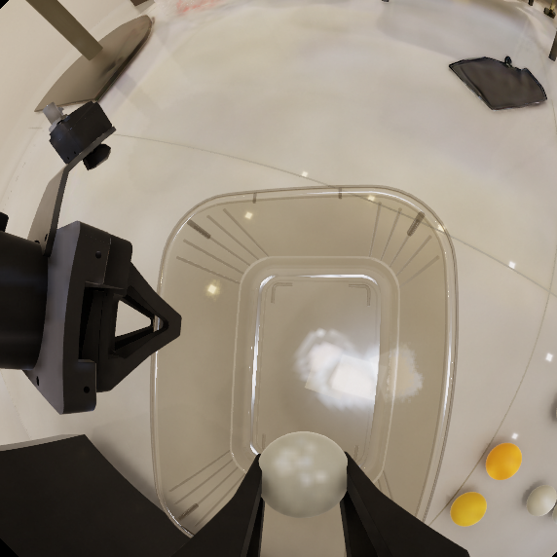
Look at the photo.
Tell me whether pixel (145, 292) is closer to the camera than pixel (124, 494).
Answer: Yep.
Tell me the distance from the viewpoint to the yellow ball near (476, 506). [centimeters]
Answer: 14.0 centimeters.
So how far away from us is pixel (102, 488) in this picture in centimeters?
Answer: 20.6 centimeters.
How far away does pixel (394, 528) sit from the point where this was shot in centimeters?
Answer: 4.7 centimeters.
Please estimate how far the yellow ball near (476, 506) lies from pixel (307, 453). [centimeters]
Answer: 24.6 centimeters.
Depth estimate for pixel (113, 263), please. [centimeters]
Answer: 8.7 centimeters.
Range to pixel (69, 254) in centimeters?
Answer: 6.8 centimeters.
What distance separates pixel (307, 453) from the camera in centimeters?
Answer: 8.6 centimeters.
